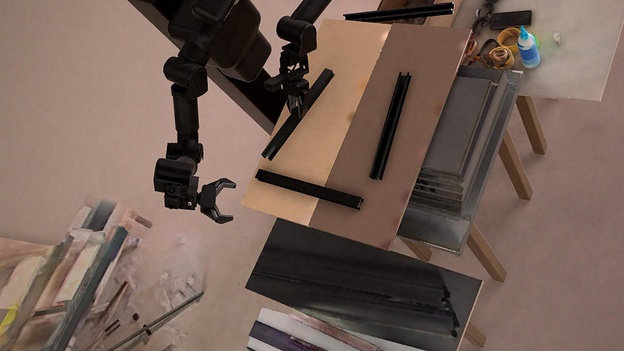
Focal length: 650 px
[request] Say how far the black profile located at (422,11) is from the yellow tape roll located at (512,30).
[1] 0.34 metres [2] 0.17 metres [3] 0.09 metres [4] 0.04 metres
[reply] 1
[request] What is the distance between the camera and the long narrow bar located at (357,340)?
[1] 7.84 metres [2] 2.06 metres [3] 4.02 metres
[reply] 2
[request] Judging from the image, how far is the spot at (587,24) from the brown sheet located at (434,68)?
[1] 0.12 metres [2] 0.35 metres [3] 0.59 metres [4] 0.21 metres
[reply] 3
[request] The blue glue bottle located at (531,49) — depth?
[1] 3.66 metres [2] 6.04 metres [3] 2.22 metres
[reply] 3
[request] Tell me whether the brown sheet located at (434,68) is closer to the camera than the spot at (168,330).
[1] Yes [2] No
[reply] 1
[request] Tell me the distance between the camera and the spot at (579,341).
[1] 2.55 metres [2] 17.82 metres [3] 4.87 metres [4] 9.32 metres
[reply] 1
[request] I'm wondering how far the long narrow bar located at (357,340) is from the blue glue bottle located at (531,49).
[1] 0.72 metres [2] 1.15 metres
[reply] 2
